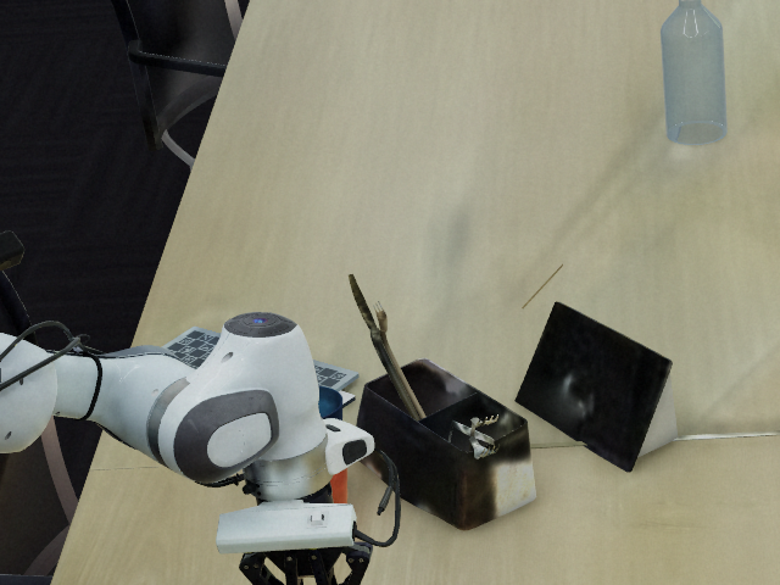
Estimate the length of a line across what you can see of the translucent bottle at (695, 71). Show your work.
Physical size ≈ 9.7 cm
Endpoints: (663, 73), (725, 70)
Size in pixels = √((725 - 663)² + (73 - 70)²) = 62 px
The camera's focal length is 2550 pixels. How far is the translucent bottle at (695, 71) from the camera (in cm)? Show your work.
Depth = focal length × physical size / size in pixels = 2550 × 9.7 / 62 = 399.0 cm
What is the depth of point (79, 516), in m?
3.21
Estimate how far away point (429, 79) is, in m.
4.40
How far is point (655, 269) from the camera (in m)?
3.68
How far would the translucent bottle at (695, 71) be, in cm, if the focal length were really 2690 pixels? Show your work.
Depth = focal length × physical size / size in pixels = 2690 × 9.7 / 62 = 420.9 cm
